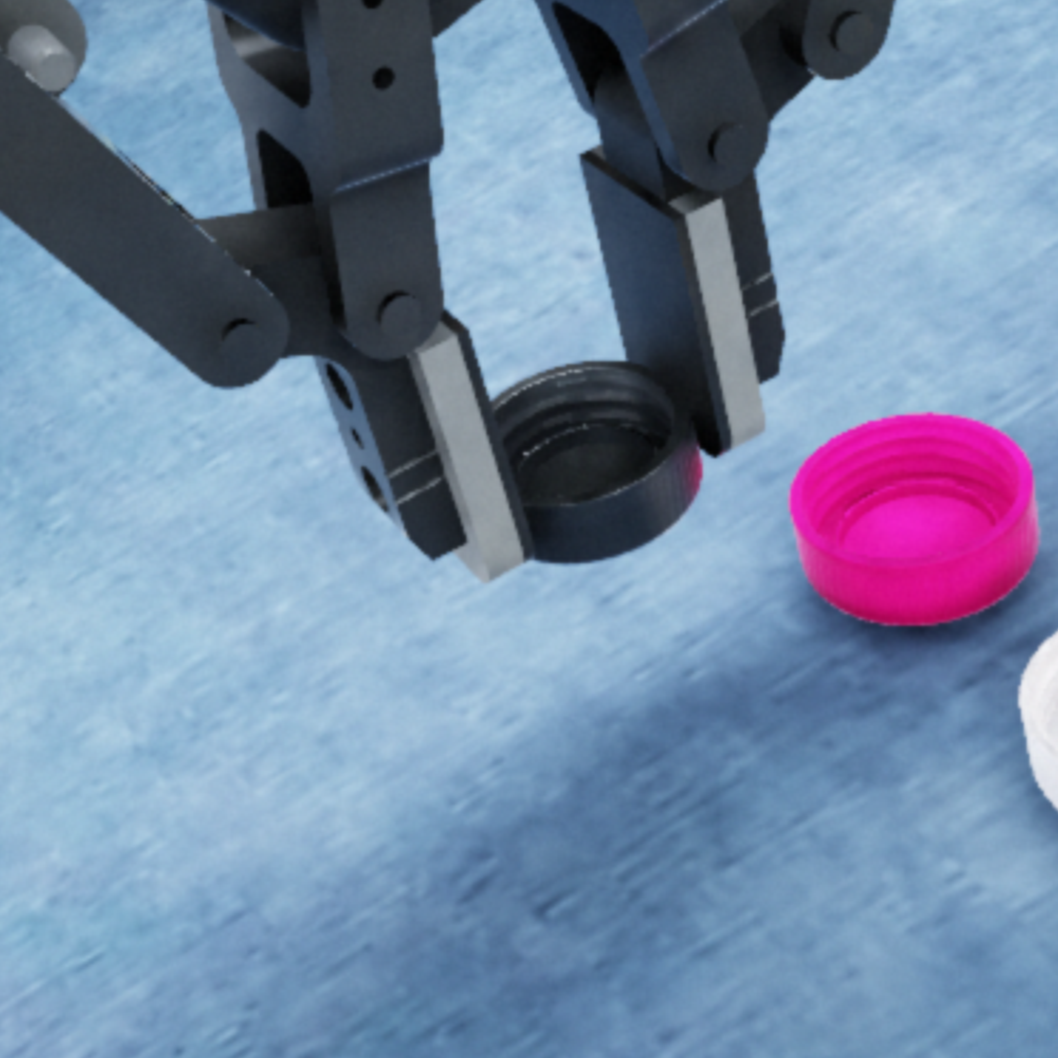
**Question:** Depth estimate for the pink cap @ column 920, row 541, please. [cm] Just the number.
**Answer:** 33.5

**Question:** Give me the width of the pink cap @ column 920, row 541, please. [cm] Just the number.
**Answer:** 3.2

